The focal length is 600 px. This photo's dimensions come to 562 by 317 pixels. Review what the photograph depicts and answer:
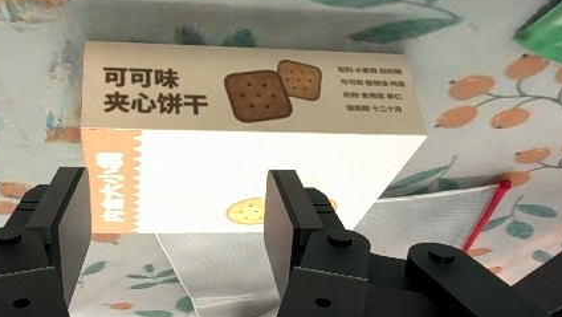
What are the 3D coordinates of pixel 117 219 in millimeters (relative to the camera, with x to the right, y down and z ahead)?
(-84, 31, 296)

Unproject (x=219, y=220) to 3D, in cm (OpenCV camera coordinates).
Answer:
(-3.3, 3.3, 31.1)

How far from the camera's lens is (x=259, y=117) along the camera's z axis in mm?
248

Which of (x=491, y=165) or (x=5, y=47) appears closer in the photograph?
(x=5, y=47)

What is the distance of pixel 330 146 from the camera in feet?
0.856

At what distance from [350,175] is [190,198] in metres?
0.077

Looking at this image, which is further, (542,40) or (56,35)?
(542,40)

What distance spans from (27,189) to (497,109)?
0.275 meters

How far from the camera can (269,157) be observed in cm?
26.2

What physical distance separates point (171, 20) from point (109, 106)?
0.149 feet

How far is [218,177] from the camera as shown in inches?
10.68

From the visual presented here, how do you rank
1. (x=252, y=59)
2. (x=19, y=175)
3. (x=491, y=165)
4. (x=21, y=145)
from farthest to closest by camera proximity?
(x=491, y=165) > (x=19, y=175) > (x=21, y=145) > (x=252, y=59)

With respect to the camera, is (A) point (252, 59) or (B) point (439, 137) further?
(B) point (439, 137)

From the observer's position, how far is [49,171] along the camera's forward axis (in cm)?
33.6

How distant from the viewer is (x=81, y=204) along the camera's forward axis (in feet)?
0.466

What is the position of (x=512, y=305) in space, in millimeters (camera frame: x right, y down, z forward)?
(38, 25, 103)

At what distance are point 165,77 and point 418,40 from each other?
4.60 inches

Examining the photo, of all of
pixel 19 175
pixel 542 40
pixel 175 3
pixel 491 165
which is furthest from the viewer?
pixel 491 165

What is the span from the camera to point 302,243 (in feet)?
0.414

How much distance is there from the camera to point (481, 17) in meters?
0.275

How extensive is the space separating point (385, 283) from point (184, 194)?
17.9 cm

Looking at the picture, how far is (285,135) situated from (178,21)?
65mm

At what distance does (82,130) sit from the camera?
0.227 meters
